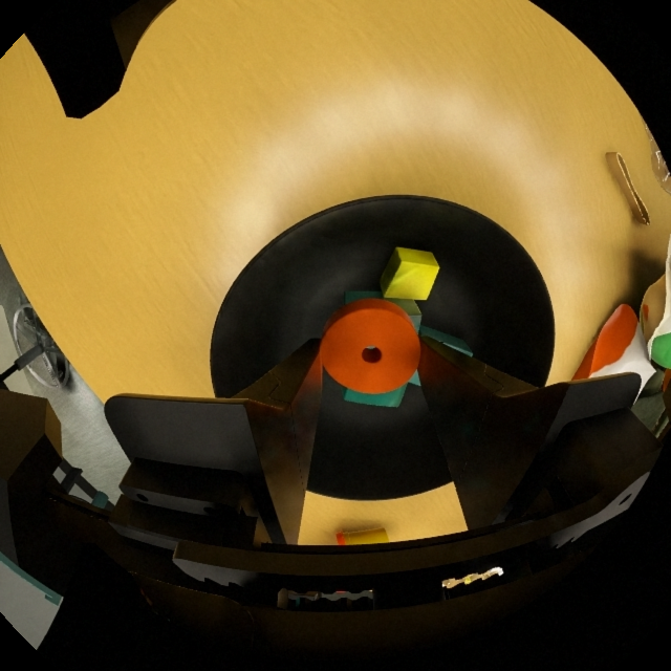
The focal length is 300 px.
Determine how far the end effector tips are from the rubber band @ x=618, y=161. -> 24cm
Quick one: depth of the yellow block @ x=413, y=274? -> 15cm
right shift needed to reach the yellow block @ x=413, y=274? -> yes
